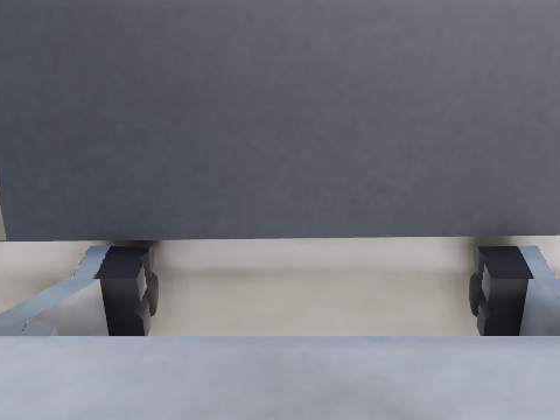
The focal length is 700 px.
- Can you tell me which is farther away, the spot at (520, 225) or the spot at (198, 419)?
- The spot at (520, 225).
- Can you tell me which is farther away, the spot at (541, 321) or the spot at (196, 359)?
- The spot at (541, 321).
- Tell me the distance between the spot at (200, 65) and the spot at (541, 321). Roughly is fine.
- 9 cm.
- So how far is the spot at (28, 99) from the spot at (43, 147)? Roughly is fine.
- 1 cm.
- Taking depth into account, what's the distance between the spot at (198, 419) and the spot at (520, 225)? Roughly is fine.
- 10 cm.
